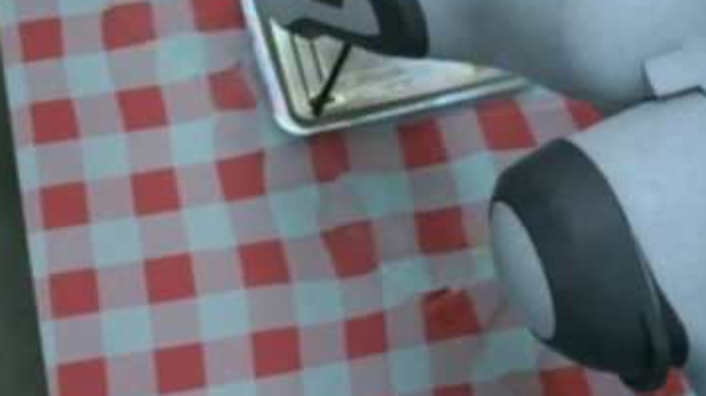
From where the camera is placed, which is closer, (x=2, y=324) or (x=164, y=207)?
(x=164, y=207)

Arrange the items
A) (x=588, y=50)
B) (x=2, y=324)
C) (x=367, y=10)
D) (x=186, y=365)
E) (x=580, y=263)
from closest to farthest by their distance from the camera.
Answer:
1. (x=580, y=263)
2. (x=588, y=50)
3. (x=367, y=10)
4. (x=186, y=365)
5. (x=2, y=324)

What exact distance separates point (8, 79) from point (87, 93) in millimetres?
76

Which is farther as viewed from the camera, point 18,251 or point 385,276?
point 18,251

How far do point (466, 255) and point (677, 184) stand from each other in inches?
23.69

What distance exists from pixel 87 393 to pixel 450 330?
1.035 ft

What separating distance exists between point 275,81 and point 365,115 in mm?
89

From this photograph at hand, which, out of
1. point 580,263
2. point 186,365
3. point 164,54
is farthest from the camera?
point 164,54

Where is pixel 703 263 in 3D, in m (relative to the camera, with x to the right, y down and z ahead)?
(0.149, 0.028, 0.571)

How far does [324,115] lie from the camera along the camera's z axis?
1212 millimetres

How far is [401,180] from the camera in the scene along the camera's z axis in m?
1.194

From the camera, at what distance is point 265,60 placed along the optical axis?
47.70 inches

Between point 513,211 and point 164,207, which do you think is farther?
point 164,207

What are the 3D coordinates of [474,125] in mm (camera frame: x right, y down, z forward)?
(111, -67, 1214)

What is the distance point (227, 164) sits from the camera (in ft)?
3.918

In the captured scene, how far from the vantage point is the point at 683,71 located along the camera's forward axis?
2.008 ft

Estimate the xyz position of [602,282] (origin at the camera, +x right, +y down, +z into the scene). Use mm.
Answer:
(106, 36, 569)

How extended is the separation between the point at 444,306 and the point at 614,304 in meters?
0.588

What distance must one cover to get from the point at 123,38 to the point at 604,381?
1.761 feet

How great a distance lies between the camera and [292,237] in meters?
1.173

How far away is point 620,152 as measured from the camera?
0.587 meters

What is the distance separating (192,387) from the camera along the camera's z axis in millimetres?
1125

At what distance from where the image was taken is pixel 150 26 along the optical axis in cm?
123.9
